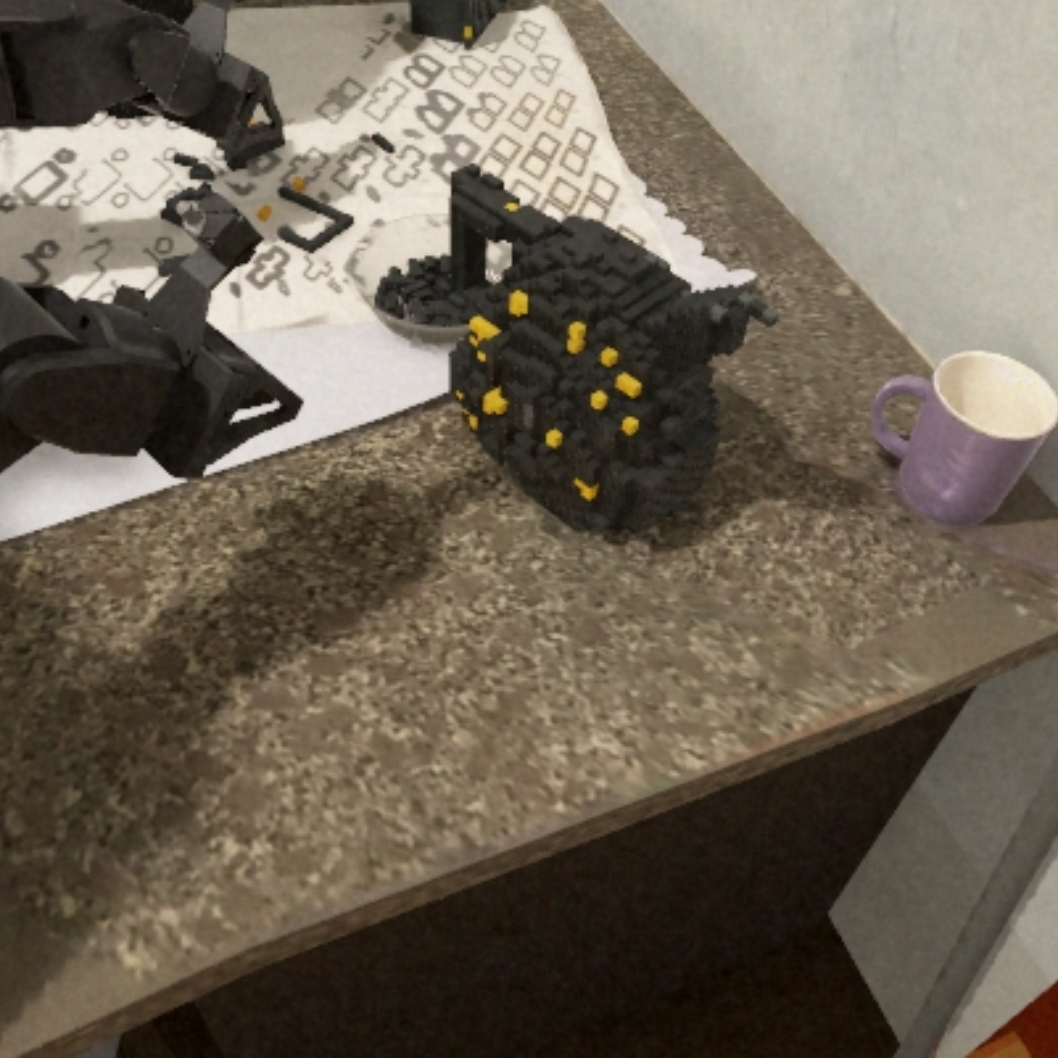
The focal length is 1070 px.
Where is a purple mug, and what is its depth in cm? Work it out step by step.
Pixel: (993, 441)
Endpoints: (907, 495), (1002, 356)
Apparent span = √((1002 − 907)² + (495 − 356)²) = 168 px
Actual span ≈ 12.3 cm
Distance = focal length × actual span ÷ apparent span = 1070 × 12.3 ÷ 168 = 78.3 cm
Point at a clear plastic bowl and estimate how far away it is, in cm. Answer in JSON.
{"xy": [373, 257], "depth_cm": 88.5}
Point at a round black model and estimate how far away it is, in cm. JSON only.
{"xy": [639, 402], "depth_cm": 68.0}
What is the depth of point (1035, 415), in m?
0.783
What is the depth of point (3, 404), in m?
0.473
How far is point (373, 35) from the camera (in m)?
1.204
